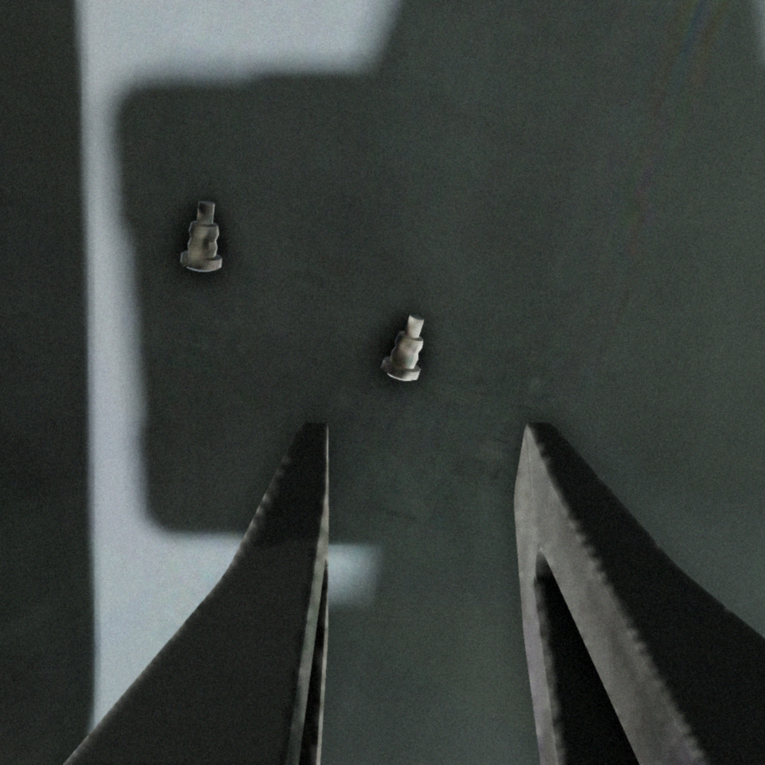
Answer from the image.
[INFO] the small grey stepped cylinder at (400, 355) lateral displacement relative to the gripper: left: 0.2 centimetres
[INFO] fingertips to the small grey stepped cylinder at (400, 355) along approach axis: 1.7 centimetres
[INFO] depth at the surface at (152, 4): 12.1 centimetres
[INFO] the surface at (724, 594) fingertip range: 6.7 centimetres
